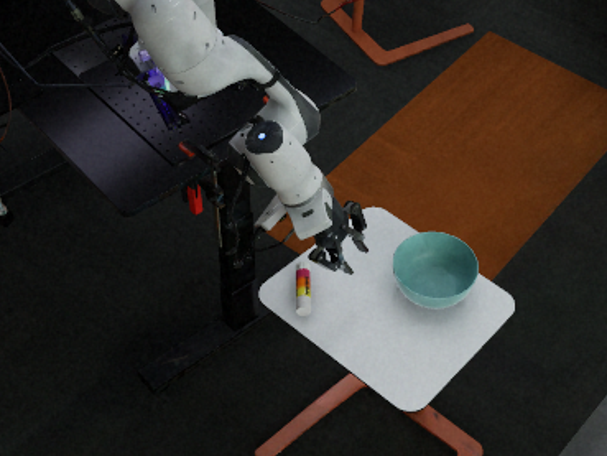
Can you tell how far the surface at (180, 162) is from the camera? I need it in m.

2.10

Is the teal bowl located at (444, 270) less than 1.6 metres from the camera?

No

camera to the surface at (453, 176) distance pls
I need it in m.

3.18

